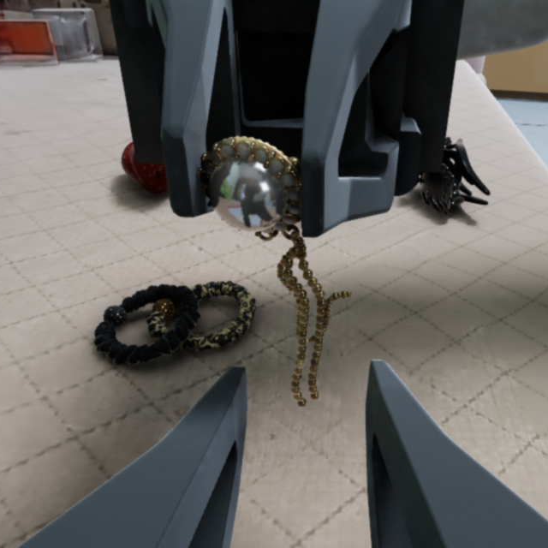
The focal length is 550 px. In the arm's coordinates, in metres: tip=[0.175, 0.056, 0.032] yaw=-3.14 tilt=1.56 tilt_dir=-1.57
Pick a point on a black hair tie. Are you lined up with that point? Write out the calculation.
Black hair tie: at (168, 292)
Where the gripper would land if lowered straight down: below the image
Offset right in the image ~ -0.087 m
Offset up in the image ~ 0.181 m
Image right, in the arm's axes = (cos(yaw), sin(yaw)) = (cos(-3.14), sin(-3.14)) = (-1.000, -0.002)
Image up, in the arm's axes = (-sin(yaw), cos(yaw)) = (0.002, -1.000)
Move = offset right * image right + offset up * image up = -0.087 * (-1.000, -0.002) + 0.181 * (0.002, -1.000) = (0.087, -0.181) m
Target = tip + move = (0.175, 0.056) + (0.087, -0.181) = (0.262, -0.125) m
Distance to move = sqrt(0.087**2 + (-0.181)**2) = 0.201 m
Lined up (within 0.02 m)? 0.201 >= 0.02, so no
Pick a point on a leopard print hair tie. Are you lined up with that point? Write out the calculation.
Leopard print hair tie: at (241, 327)
Where the gripper would land if lowered straight down: below the image
Offset right in the image ~ -0.042 m
Offset up in the image ~ 0.164 m
Image right, in the arm's axes = (cos(yaw), sin(yaw)) = (cos(-3.14), sin(-3.14)) = (-1.000, -0.002)
Image up, in the arm's axes = (-sin(yaw), cos(yaw)) = (0.002, -1.000)
Move = offset right * image right + offset up * image up = -0.042 * (-1.000, -0.002) + 0.164 * (0.002, -1.000) = (0.042, -0.164) m
Target = tip + move = (0.175, 0.056) + (0.042, -0.164) = (0.217, -0.108) m
Distance to move = sqrt(0.042**2 + (-0.164)**2) = 0.169 m
Lined up (within 0.02 m)? 0.169 >= 0.02, so no
